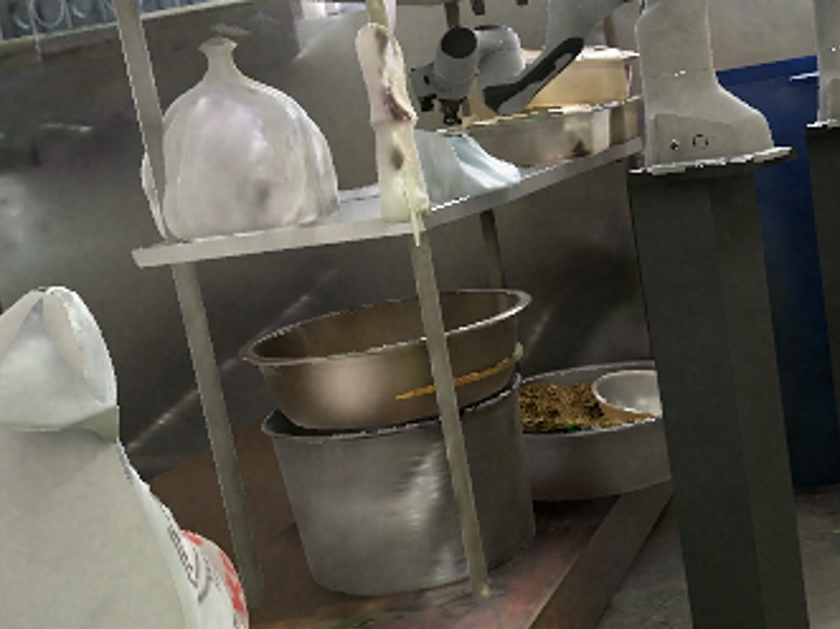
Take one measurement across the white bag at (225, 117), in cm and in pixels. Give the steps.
True span ~ 33.1 cm
Endpoints: (208, 41), (251, 233)
Apparent span = sqrt((251 - 208)**2 + (233 - 41)**2) = 197 px
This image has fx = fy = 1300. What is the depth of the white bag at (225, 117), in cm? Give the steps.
Depth = focal length * true span / apparent span = 1300 * 33.1 / 197 = 218.4 cm
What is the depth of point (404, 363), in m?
2.150
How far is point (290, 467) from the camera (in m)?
2.271
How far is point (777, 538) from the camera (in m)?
2.098
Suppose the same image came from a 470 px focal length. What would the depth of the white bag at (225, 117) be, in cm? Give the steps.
Depth = focal length * true span / apparent span = 470 * 33.1 / 197 = 79.0 cm
